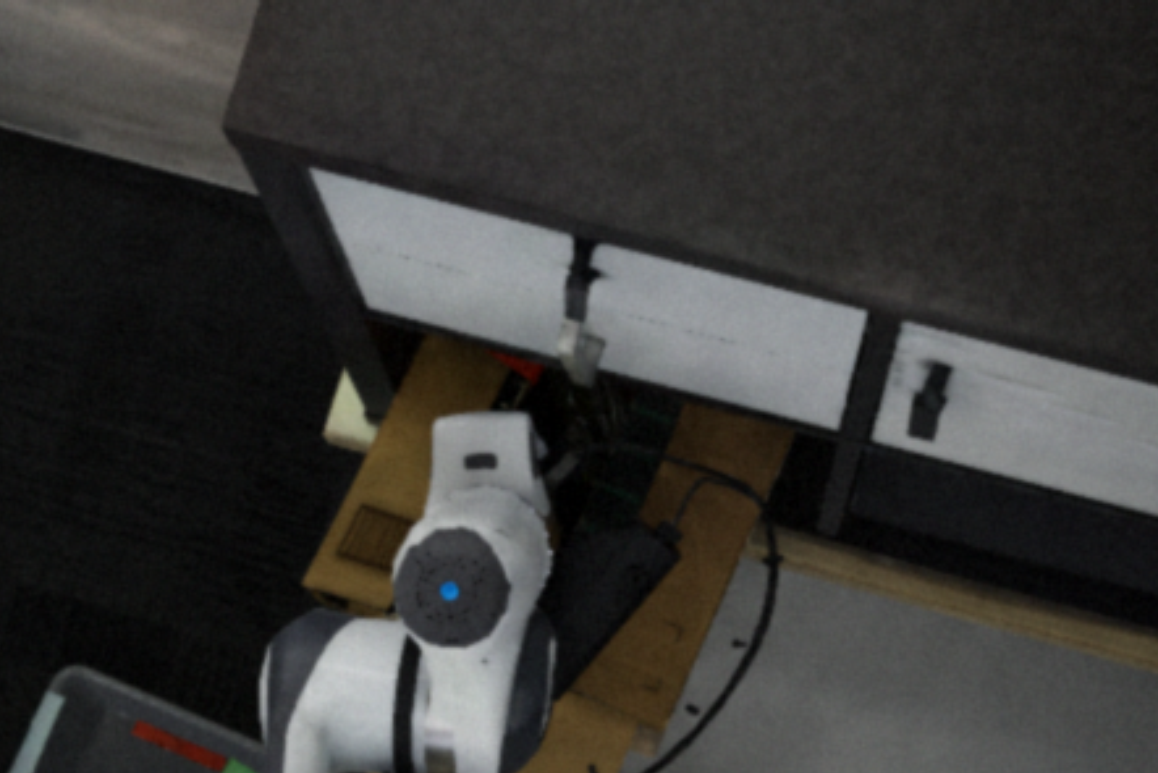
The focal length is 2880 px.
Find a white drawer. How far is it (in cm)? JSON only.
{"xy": [538, 313], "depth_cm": 183.3}
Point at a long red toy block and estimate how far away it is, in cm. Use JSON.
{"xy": [195, 755], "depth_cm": 312.5}
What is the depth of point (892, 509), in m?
2.195
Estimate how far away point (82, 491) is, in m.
3.218
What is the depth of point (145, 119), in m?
3.312
